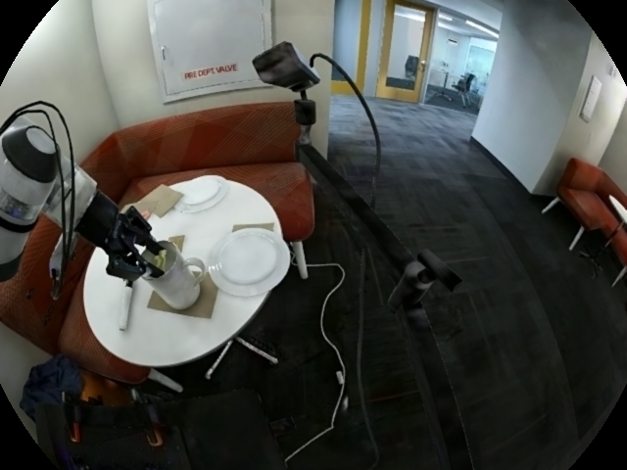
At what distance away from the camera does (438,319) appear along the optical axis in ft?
3.706

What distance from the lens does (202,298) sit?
0.449 metres

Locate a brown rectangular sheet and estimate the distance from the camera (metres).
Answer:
(209,292), 0.459 metres

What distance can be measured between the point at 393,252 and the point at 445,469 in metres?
0.184

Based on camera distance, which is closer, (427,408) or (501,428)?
(427,408)

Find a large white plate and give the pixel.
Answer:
(209, 191)

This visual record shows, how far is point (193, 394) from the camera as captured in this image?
84.7 centimetres

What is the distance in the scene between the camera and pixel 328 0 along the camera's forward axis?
0.817 metres

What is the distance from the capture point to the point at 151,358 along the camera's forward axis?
34.9 cm

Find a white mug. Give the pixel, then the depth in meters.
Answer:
(182,287), 0.389 meters

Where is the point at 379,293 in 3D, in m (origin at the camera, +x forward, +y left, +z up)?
(1.252, -0.363, -0.320)

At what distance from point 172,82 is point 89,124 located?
1.972 ft

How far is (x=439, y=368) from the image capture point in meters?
0.141

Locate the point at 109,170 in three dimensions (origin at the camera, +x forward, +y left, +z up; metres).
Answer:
(0.984, 1.173, 0.368)

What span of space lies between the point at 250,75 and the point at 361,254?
4.104 ft

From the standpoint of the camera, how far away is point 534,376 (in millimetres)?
801

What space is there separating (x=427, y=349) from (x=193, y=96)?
160.6 centimetres

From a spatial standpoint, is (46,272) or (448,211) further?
(448,211)

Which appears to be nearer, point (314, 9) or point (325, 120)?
point (314, 9)

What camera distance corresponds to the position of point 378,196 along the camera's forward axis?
1.820 meters
